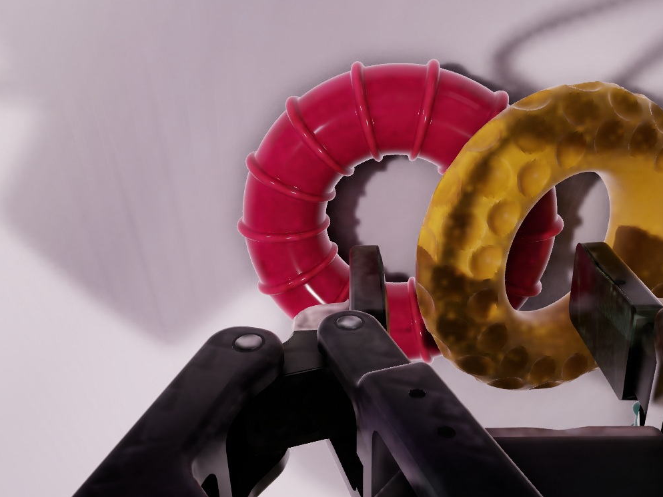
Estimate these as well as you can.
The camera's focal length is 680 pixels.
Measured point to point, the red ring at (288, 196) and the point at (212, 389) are 3.7 inches apart.
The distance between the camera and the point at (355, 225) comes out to 8.7 inches.
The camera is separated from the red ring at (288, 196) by 7.6 inches.
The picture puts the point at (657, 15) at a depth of 7.4 inches.
